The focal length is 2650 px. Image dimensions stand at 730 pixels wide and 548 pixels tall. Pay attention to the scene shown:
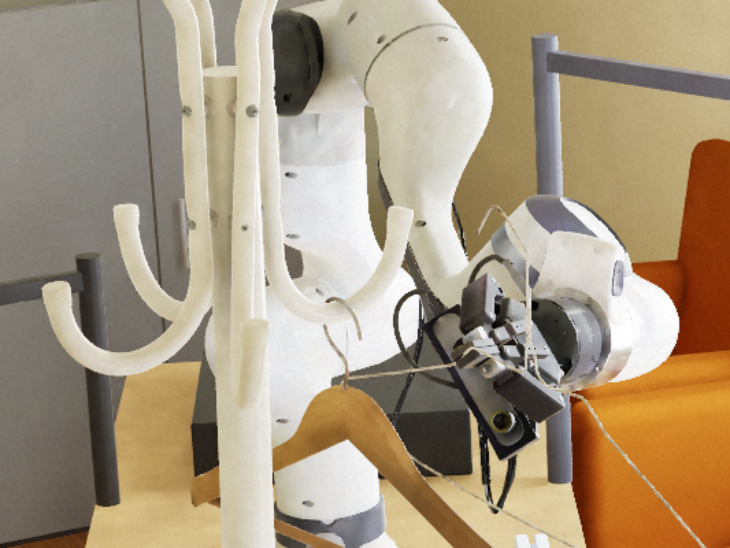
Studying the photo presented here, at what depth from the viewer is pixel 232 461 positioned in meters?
1.858

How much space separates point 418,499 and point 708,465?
2.081 meters

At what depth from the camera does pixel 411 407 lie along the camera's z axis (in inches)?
134.61

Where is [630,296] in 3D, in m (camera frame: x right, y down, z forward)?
(0.226, 0.019, 2.251)

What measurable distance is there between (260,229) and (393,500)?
156.3 cm

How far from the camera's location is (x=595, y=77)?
3.173m

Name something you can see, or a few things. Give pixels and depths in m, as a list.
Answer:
- white coat rack [248,134]: 1.775 m
- wooden hanger [317,428]: 1.955 m

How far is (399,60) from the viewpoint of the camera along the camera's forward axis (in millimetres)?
2412

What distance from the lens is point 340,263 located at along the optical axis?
8.934 ft

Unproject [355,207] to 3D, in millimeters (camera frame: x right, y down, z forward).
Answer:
(-10, -68, 2694)

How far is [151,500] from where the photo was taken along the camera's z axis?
339.3 centimetres

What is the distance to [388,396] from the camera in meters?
3.466

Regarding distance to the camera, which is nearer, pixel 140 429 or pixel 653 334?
pixel 653 334

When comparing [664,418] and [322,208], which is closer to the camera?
[322,208]

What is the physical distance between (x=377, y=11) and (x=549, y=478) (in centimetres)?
108.3

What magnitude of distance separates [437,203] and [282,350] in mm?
339

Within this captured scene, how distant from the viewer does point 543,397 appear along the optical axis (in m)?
2.082

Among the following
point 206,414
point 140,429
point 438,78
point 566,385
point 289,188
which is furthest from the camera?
point 140,429
